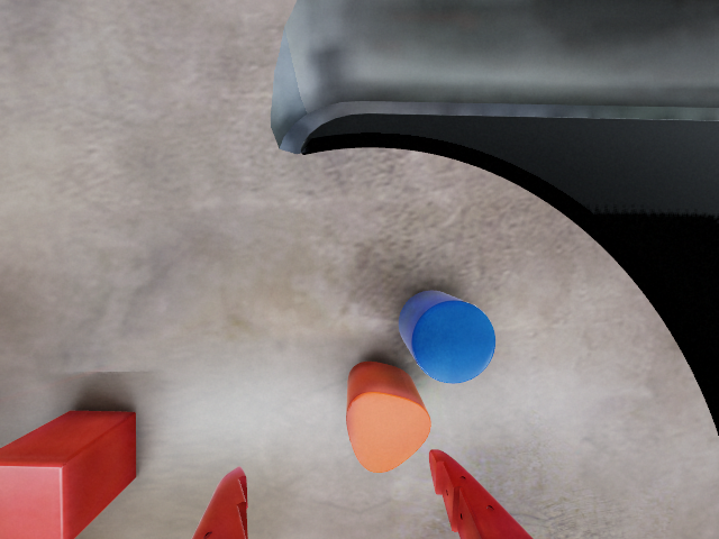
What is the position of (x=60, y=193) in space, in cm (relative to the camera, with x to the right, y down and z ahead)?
(-15.8, -4.0, 14.4)

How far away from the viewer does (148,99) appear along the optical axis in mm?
142

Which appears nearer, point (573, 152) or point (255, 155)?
point (573, 152)

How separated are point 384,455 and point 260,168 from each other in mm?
152

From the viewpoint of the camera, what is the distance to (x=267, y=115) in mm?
144

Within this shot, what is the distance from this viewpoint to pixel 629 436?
15.8cm

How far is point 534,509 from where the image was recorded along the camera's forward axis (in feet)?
0.52

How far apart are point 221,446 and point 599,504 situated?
222 millimetres

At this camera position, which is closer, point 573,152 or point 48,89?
point 573,152

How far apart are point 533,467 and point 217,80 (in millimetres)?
277

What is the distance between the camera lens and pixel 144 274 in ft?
0.48

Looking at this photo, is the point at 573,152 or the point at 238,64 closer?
the point at 573,152

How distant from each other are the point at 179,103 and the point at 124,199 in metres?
0.06

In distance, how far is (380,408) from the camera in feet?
0.39

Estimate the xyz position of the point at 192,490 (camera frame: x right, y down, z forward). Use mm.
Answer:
(-94, 124, 153)

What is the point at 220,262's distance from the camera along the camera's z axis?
5.80 inches

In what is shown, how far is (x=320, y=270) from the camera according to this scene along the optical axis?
14.9 centimetres
